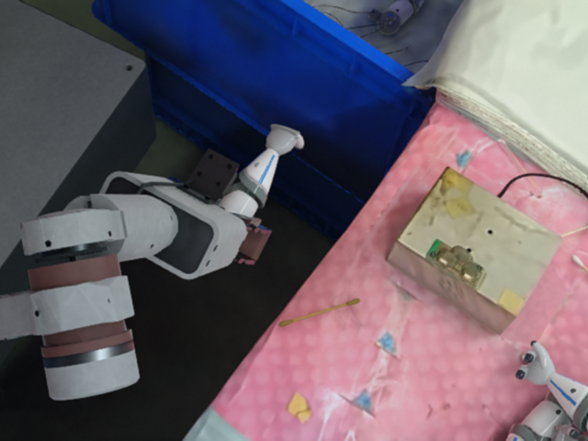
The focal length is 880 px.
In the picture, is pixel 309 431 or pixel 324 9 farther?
pixel 324 9

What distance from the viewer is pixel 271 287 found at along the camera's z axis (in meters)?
1.52

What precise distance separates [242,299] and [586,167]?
0.78 meters

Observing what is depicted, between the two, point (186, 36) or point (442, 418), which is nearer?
point (442, 418)

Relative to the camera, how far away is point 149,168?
1603 millimetres

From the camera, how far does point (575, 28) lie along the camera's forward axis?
925mm

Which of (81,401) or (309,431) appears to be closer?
(309,431)

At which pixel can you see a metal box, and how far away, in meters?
(460, 215), 0.786 meters

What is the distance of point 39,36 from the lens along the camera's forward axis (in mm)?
1226

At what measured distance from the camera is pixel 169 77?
1.53m

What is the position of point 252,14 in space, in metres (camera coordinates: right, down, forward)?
(-0.052, -0.255, 1.095)

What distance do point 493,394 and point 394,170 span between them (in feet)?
0.77

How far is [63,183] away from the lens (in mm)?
1139

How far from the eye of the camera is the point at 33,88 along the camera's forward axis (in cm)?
119.1

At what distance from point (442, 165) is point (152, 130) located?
0.61 m

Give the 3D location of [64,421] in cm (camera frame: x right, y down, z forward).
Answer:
(-36.3, 31.8, 140.5)

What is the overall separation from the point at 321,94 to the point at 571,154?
37.4cm

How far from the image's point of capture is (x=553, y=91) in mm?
891
